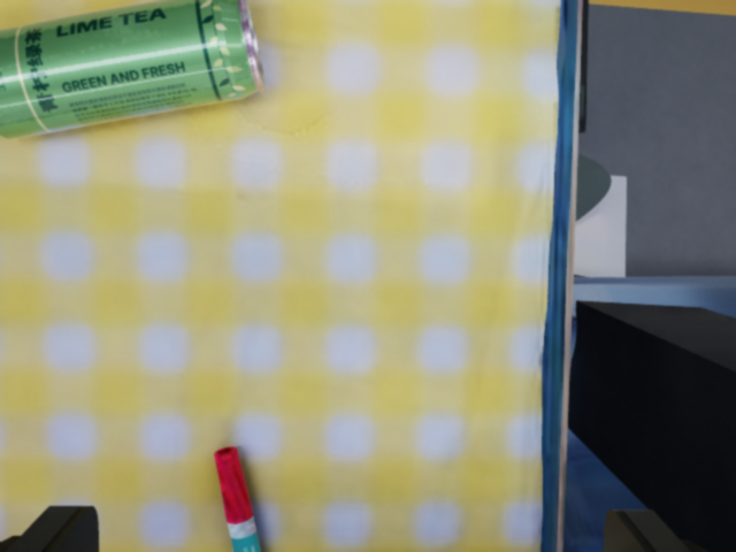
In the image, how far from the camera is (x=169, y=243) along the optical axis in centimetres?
48.1

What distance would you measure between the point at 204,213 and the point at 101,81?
0.10 m

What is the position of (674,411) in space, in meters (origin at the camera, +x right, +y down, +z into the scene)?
(0.236, 0.104, 0.634)

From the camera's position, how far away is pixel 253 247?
1.585 ft

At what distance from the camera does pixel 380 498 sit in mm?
502

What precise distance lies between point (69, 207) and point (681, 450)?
0.46 m

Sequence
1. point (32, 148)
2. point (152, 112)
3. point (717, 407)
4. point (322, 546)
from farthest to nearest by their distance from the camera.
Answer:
1. point (717, 407)
2. point (322, 546)
3. point (32, 148)
4. point (152, 112)

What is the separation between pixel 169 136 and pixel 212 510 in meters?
0.22

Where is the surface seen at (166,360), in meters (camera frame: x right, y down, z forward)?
(-0.119, 0.050, 0.488)

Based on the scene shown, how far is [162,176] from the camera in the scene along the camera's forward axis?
47.7 cm

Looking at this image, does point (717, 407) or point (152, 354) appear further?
point (717, 407)

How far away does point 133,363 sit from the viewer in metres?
0.49

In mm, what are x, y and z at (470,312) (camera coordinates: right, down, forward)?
(61, 22, 492)

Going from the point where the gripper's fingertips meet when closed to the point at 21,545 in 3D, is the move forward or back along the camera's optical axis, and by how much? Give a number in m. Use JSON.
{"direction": "back", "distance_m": 0.026}

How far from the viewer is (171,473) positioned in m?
0.49

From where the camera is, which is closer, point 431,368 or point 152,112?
point 152,112

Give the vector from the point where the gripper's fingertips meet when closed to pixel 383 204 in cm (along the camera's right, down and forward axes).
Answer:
(1.2, -9.0, 33.8)

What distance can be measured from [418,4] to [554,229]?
6.05 inches

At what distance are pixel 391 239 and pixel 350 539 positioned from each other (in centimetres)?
18.5

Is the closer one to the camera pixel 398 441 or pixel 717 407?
pixel 398 441

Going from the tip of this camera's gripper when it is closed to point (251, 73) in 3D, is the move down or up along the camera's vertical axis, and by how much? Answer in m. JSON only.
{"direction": "up", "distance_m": 0.153}

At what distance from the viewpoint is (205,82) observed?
0.42 meters

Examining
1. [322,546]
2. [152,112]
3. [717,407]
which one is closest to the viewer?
[152,112]

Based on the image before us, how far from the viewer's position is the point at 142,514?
19.55 inches

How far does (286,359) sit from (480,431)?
12.5 cm

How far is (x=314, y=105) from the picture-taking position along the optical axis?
1.563 ft

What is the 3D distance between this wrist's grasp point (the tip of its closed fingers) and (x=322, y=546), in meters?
0.38
